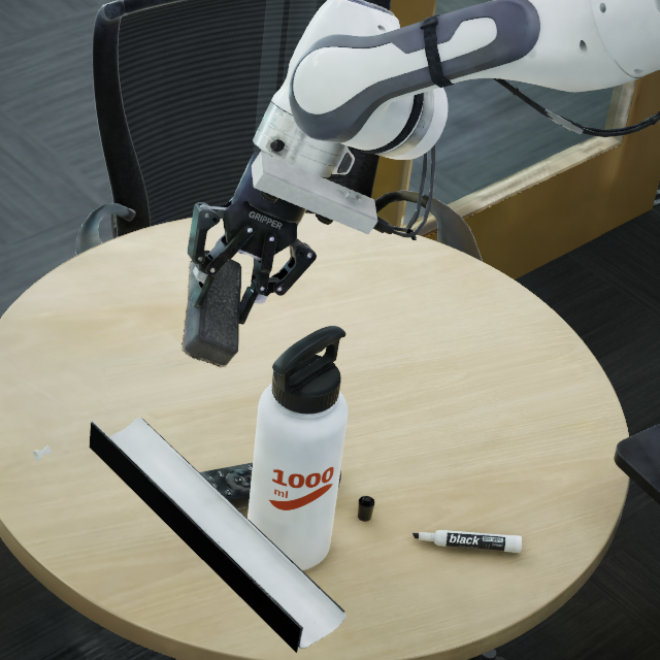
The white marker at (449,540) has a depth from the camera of 203 cm.
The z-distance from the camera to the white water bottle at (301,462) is 189 cm.
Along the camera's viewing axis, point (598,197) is 356 cm out.
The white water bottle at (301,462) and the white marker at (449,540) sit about 23 cm from each other.
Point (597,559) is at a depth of 206 cm.
